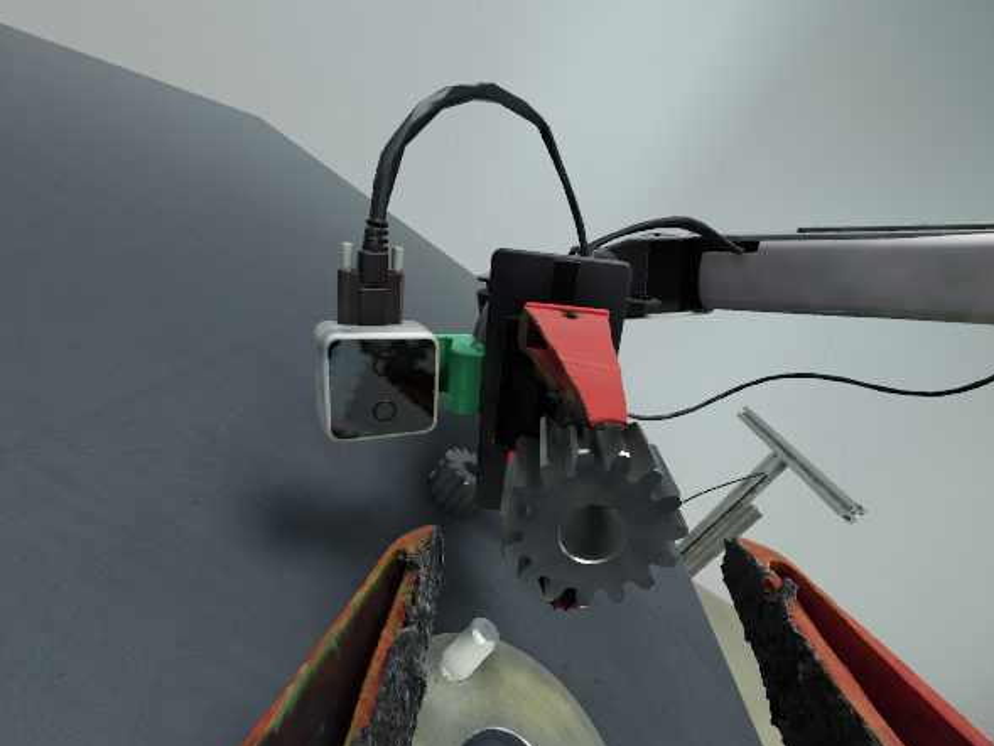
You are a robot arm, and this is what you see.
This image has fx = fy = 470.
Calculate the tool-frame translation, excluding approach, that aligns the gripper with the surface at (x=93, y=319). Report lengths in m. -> Go 0.245 metres to the left and 0.019 metres up.
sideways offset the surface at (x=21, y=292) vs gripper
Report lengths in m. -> Roughly 0.266 metres to the left.
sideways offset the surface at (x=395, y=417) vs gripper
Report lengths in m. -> Roughly 0.065 metres to the left.
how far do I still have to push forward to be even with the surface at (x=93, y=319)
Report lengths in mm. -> The surface at (x=93, y=319) is 166 millimetres ahead.
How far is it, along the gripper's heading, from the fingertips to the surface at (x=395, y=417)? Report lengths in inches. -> 3.3 inches ahead.
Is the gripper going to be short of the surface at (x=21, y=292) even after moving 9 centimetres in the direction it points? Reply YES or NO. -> YES.
